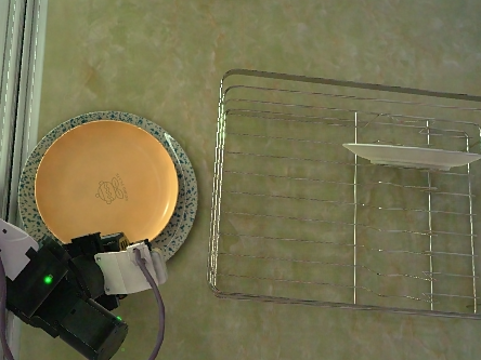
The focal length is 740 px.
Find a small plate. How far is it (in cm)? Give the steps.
Position in the image: (457, 159)
Endpoints: (352, 151), (470, 162)
Apparent size = sqrt((470 - 352)^2 + (162 - 151)^2) = 119 px
Actual size: about 14.9 cm
Distance from the camera = focal length * actual size / apparent size = 740 * 14.9 / 119 = 92.7 cm
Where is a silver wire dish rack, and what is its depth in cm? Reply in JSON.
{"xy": [360, 307], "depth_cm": 92.4}
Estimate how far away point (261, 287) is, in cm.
103.0
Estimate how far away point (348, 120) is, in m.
1.080
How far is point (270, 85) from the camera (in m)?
1.122
